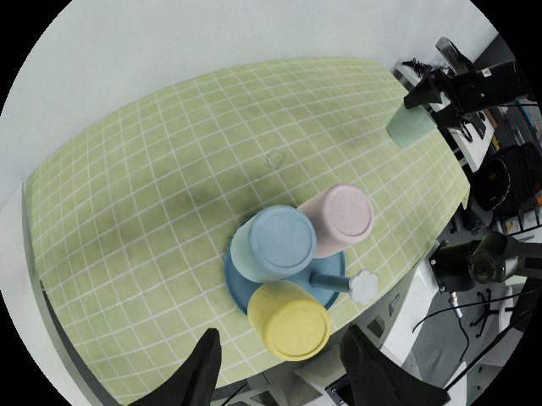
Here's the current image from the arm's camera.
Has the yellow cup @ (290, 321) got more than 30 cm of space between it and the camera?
nope

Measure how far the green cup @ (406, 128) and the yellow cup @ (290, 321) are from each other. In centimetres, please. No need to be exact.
33 cm

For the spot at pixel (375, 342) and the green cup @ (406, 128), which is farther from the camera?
the spot at pixel (375, 342)

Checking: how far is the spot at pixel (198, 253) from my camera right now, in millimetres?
265 mm

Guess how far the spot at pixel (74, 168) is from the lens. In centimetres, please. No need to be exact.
27 cm

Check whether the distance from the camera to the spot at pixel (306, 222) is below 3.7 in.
nope

